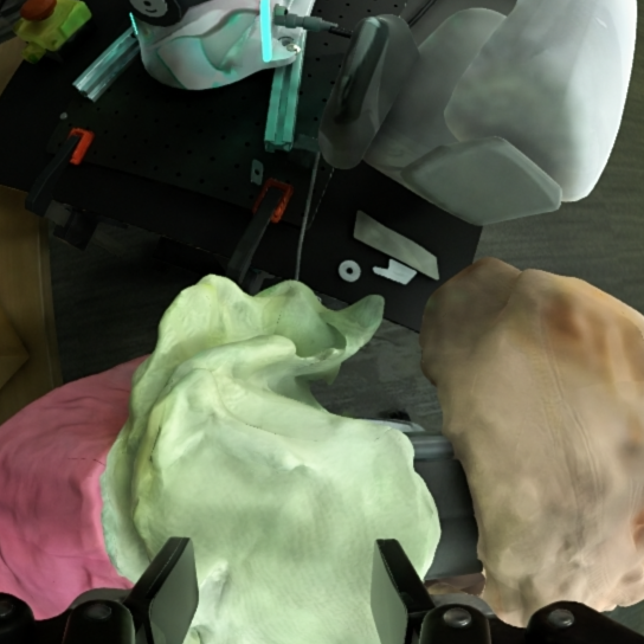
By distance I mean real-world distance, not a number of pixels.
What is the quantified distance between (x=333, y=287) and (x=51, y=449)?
0.29 m

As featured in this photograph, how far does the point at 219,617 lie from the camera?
11.9 cm

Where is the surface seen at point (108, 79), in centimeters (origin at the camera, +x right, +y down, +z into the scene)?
(-22.5, -27.2, 37.5)

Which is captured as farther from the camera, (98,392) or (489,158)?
(98,392)

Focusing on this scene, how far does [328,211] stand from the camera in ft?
1.30

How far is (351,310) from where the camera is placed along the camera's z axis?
23.4 cm

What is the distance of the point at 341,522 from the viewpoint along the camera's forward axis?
0.12 meters

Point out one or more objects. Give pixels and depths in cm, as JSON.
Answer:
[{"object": "stop button", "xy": [63, 21], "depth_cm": 34.8}]

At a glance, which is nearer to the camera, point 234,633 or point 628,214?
point 234,633

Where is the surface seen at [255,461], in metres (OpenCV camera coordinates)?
(-0.019, 0.040, 0.117)

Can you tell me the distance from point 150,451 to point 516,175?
163 millimetres

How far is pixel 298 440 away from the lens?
0.430ft

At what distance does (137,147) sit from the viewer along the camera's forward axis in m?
0.38

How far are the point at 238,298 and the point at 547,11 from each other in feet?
0.67

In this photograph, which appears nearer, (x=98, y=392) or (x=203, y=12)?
(x=98, y=392)

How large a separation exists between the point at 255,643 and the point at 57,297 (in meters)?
1.31

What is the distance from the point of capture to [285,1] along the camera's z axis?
13.79 inches

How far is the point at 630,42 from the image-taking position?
12.6 centimetres
